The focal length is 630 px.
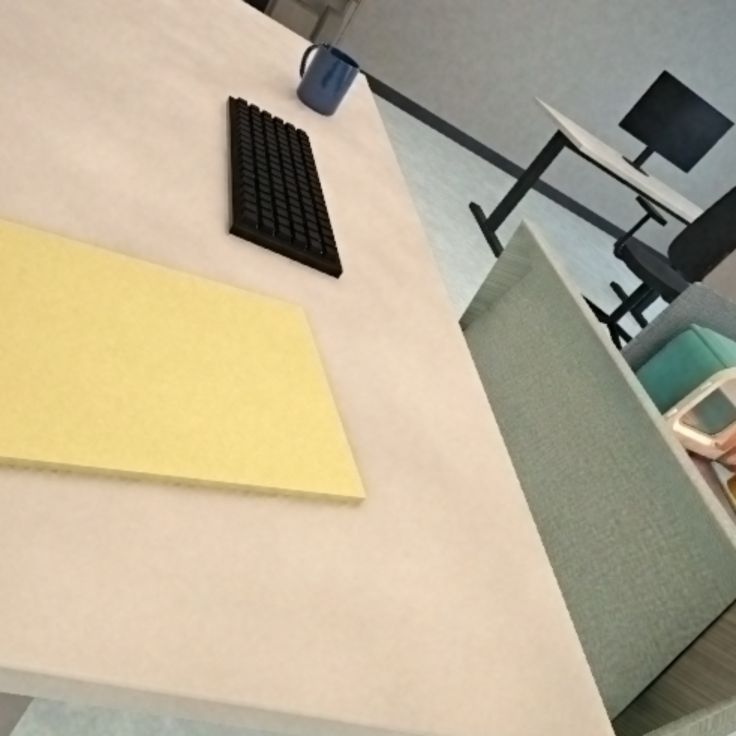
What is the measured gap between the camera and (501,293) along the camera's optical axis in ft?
3.483

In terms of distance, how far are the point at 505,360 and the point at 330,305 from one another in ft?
1.444

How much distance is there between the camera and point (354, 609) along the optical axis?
0.387m

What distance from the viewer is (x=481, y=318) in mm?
1088

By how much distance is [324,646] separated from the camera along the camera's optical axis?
0.357 m

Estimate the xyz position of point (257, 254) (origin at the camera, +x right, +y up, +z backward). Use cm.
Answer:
(-11.2, 11.5, -62.4)

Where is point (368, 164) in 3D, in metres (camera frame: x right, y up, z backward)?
(-0.001, 0.339, -1.039)

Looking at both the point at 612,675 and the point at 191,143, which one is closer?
the point at 612,675

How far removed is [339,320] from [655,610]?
16.78 inches

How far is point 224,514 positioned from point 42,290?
197mm

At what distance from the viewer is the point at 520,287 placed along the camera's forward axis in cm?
102.5

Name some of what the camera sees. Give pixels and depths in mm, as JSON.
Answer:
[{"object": "black keyboard", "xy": [267, 215], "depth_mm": 651}, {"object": "blue mug", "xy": [317, 93], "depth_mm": 1063}]

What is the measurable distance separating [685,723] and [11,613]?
1.917 ft

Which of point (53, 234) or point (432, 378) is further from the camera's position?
point (432, 378)

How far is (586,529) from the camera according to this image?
0.755 meters

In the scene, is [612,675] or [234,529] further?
[612,675]

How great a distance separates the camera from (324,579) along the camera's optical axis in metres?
0.390

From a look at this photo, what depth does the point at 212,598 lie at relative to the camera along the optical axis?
1.107 ft
